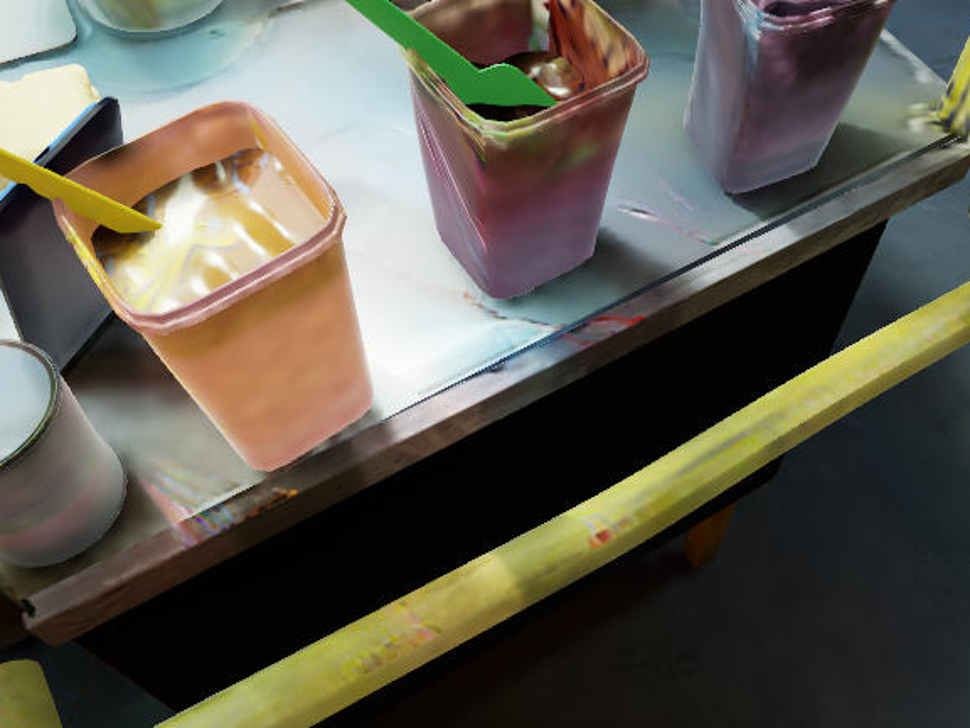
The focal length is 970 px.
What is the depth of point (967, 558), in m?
1.45
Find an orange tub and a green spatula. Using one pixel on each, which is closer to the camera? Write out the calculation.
Orange tub: at (300, 341), depth ≈ 42.8 cm
Green spatula: at (497, 86), depth ≈ 48.7 cm
Compare the depths: 42.8 < 48.7
Closer to the camera: orange tub
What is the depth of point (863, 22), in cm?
51.3
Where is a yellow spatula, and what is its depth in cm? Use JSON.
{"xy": [49, 182], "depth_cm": 38.1}
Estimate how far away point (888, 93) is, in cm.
67.5
